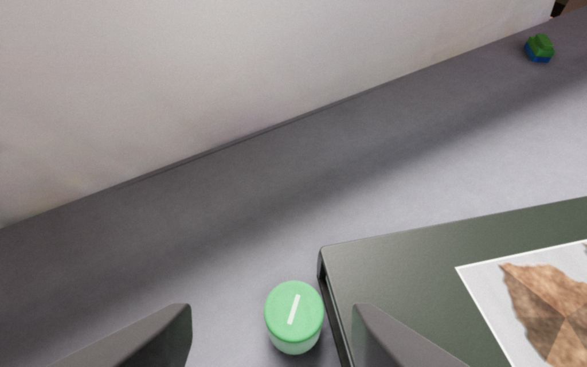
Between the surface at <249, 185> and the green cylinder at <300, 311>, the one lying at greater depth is the surface at <249, 185>.
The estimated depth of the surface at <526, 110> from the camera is 280 millimeters.
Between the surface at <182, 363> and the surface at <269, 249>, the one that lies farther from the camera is the surface at <269, 249>.
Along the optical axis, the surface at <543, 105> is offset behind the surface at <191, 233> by 81 millimeters.
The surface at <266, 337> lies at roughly 164 millimeters from the camera.
